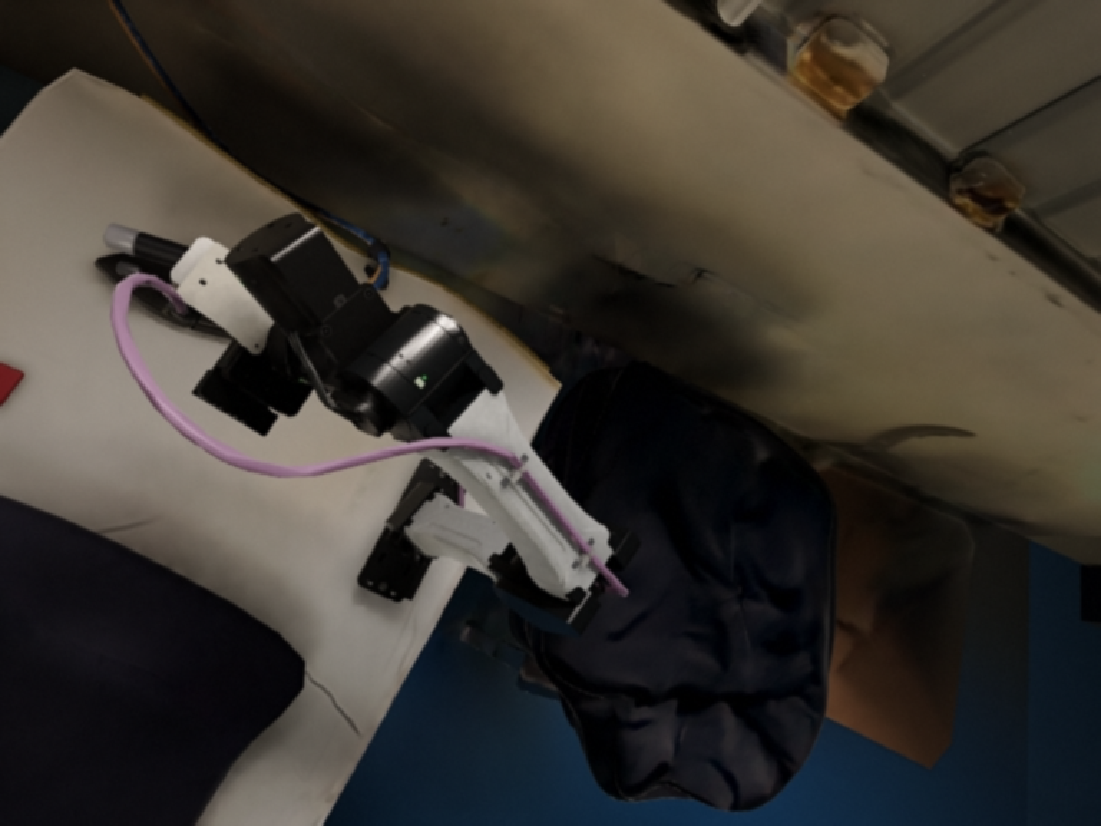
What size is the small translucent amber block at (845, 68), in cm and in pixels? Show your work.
Physical span ≈ 12.9 cm
Opposite edges: (811, 37), (871, 91)
Apparent span = √((871 - 811)² + (91 - 37)²) = 81 px
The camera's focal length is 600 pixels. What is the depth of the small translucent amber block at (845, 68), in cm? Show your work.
Depth = focal length × physical span / apparent span = 600 × 12.9 / 81 = 95.6 cm
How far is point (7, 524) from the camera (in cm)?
64.8
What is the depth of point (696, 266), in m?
1.48
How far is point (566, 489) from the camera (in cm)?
105.7
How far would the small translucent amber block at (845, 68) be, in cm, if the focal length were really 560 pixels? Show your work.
Depth = focal length × physical span / apparent span = 560 × 12.9 / 81 = 89.2 cm
